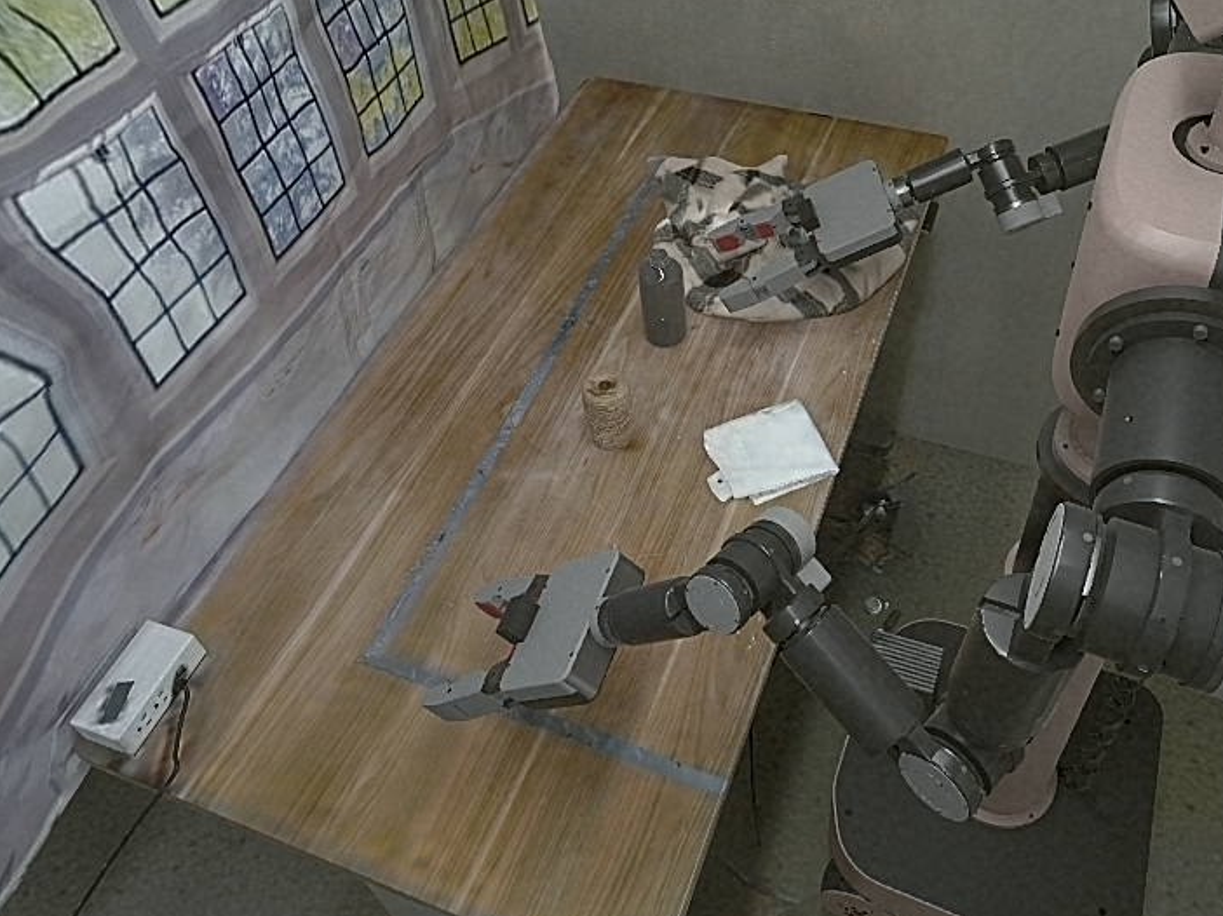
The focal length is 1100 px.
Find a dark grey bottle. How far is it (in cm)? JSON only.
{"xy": [652, 281], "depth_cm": 160.0}
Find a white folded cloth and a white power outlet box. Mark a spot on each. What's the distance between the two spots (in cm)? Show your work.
White folded cloth: at (743, 455), depth ≈ 152.9 cm
White power outlet box: at (129, 709), depth ≈ 127.3 cm
Offset across the image ≈ 76.6 cm
Depth offset = 152.9 - 127.3 = 25.6 cm
Total distance = sqrt(offset across the image^2 + depth offset^2) = sqrt(76.6^2 + 25.6^2) = 80.8 cm
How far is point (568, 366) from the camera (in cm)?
168.0
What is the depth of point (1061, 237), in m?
2.101
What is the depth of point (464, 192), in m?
1.866
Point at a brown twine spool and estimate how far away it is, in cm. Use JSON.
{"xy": [608, 424], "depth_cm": 151.8}
